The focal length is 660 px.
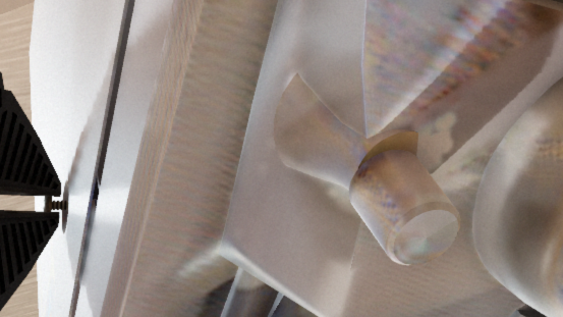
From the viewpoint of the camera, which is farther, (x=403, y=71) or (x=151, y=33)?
(x=151, y=33)

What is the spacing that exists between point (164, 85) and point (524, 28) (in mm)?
58

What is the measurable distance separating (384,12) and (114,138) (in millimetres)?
77

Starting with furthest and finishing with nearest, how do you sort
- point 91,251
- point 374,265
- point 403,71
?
point 91,251
point 374,265
point 403,71

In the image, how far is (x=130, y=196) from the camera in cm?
12.8

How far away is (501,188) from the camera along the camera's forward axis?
10.2 centimetres

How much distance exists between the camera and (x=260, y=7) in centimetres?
10.6

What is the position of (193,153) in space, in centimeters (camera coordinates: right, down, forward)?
(-1.6, -0.1, 12.1)

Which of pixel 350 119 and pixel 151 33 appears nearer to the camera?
pixel 350 119

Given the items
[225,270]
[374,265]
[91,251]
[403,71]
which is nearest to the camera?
[403,71]

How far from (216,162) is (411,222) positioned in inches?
1.79

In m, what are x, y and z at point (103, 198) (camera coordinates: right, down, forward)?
(-0.041, 0.009, 0.152)

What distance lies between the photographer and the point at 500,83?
9.5cm

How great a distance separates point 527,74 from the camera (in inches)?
3.74

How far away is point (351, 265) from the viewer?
0.12 metres

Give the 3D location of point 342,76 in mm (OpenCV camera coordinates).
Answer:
(9, -12, 96)

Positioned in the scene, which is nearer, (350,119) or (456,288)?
(350,119)

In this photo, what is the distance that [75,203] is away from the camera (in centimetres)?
17.9

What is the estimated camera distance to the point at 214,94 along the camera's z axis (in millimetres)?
114

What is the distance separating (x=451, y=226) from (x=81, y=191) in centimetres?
10.9

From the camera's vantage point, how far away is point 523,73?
95mm

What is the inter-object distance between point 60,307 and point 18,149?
0.168 feet

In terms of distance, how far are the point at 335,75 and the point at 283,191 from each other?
0.03 metres
